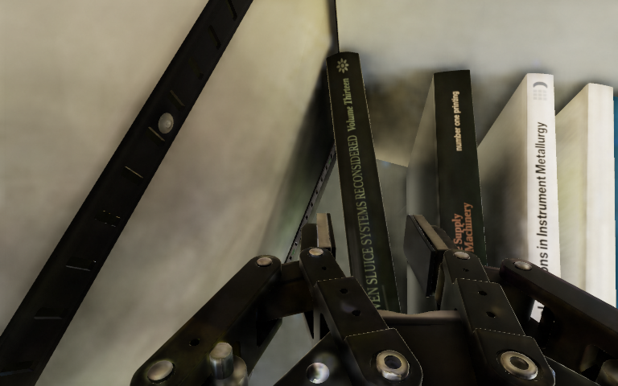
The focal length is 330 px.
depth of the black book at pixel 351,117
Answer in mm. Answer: Approx. 214 mm
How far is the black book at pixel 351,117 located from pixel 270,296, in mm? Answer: Approx. 138 mm
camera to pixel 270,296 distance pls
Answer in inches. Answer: Approx. 4.4 in
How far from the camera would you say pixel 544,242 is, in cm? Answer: Approx. 16.4 cm
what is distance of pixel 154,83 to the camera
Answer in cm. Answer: Approx. 10.1 cm
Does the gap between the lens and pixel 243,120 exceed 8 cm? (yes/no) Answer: Yes
